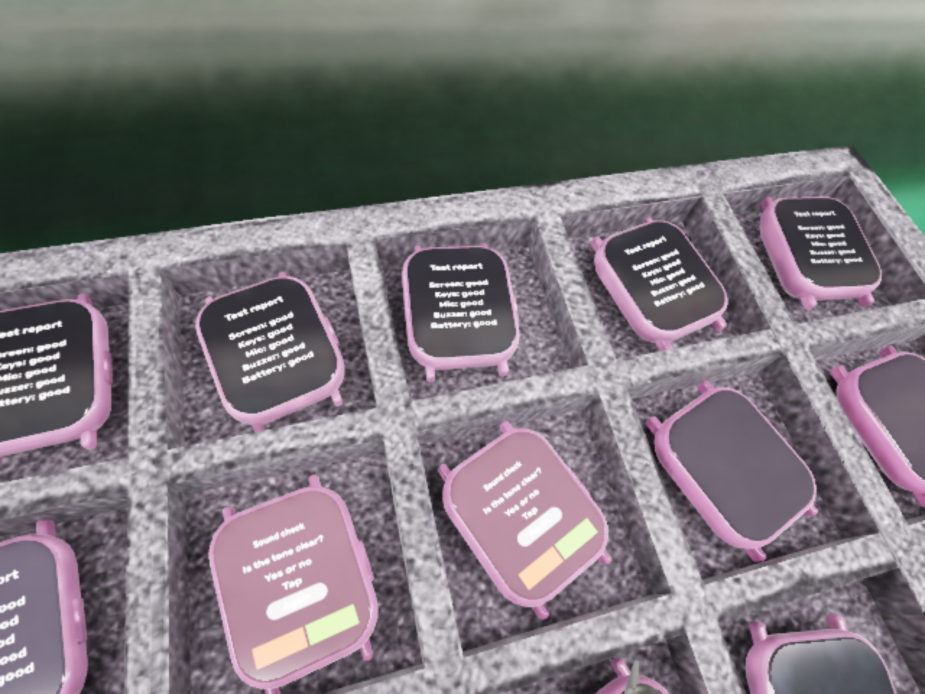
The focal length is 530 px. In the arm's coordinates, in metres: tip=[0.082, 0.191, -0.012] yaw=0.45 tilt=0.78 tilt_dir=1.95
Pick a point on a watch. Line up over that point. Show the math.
Watch: at (818, 232)
Going straight down, the gripper lands at: (425, 677)
Gap right in the picture ≈ 0.150 m
Gap up in the picture ≈ 0.147 m
Picture right, in the arm's axes = (cos(yaw), sin(yaw)) = (cos(0.45), sin(0.45)) = (0.900, 0.435)
Picture up, in the arm's axes = (-sin(yaw), cos(yaw)) = (-0.435, 0.900)
Move = gap right × picture right + gap up × picture up = 0.150 × (0.900, 0.435) + 0.147 × (-0.435, 0.900) = (0.071, 0.198) m
Target = tip + move = (0.082, 0.191) + (0.071, 0.198) = (0.153, 0.389) m
Distance to move = √(0.071² + 0.198²) = 0.210 m
Lined up before the move (within 0.02 m)? 0.210 ≥ 0.02, so no
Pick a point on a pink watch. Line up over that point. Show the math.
Pink watch: at (294, 541)
Going straight down, the gripper lands at: (425, 677)
Gap right in the picture ≈ -0.036 m
Gap up in the picture ≈ 0.032 m
Picture right, in the arm's axes = (cos(yaw), sin(yaw)) = (cos(0.45), sin(0.45)) = (0.900, 0.435)
Picture up, in the arm's axes = (-sin(yaw), cos(yaw)) = (-0.435, 0.900)
Move = gap right × picture right + gap up × picture up = -0.036 × (0.900, 0.435) + 0.032 × (-0.435, 0.900) = (-0.046, 0.013) m
Target = tip + move = (0.082, 0.191) + (-0.046, 0.013) = (0.036, 0.204) m
Distance to move = √((-0.046)² + 0.013²) = 0.048 m
Lined up before the move (within 0.02 m)? 0.048 ≥ 0.02, so no
